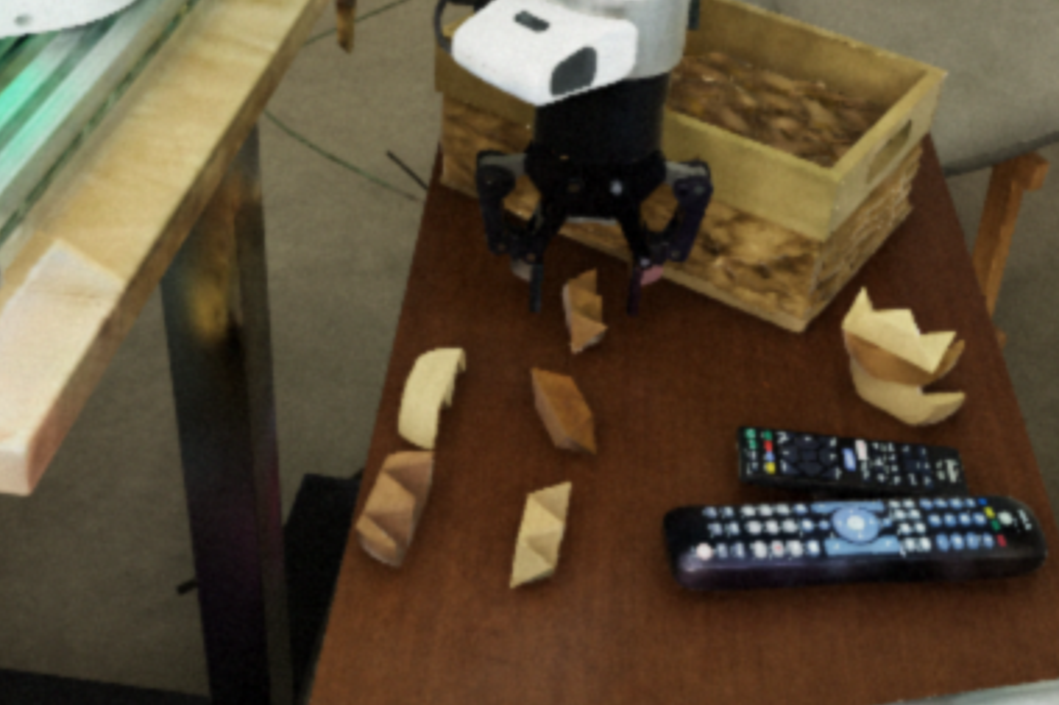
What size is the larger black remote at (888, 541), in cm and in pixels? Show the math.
Real size: about 20.6 cm
Edges: (663, 549), (1044, 536)
Size in the image = sqrt((1044 - 663)^2 + (549 - 536)^2) = 381 px
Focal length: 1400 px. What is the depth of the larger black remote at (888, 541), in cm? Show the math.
Depth = focal length * real size / size in the image = 1400 * 20.6 / 381 = 75.7 cm
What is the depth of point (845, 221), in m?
0.896
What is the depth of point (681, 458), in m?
0.807
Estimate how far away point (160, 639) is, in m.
1.367
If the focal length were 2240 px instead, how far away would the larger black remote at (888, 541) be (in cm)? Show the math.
Depth = focal length * real size / size in the image = 2240 * 20.6 / 381 = 121.1 cm
